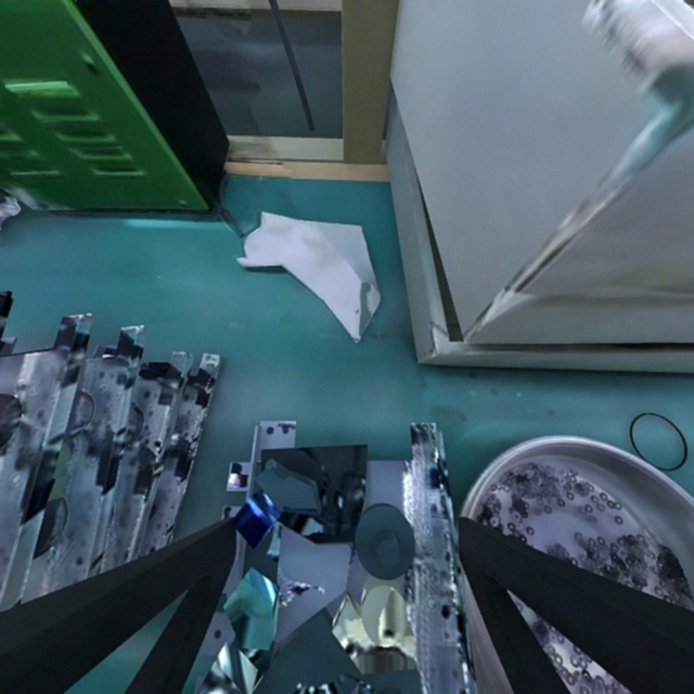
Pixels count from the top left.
[request] what's the real distance the white paper @ (326, 246) to pixel (84, 369)
a: 156 mm
b: 99 mm
c: 245 mm
d: 63 mm
[reply] a
[request] farther from camera: pixel (293, 255) or pixel (558, 145)?
a: pixel (293, 255)
b: pixel (558, 145)
[reply] a
[request] The white paper @ (326, 246) is how far from the camera?
a: 174 mm
b: 120 mm
c: 253 mm
[reply] a
[request] Which one is closer to the lens, pixel (53, 569) or the metal dish @ (604, 467), in this image?
a: the metal dish @ (604, 467)
b: pixel (53, 569)
[reply] b
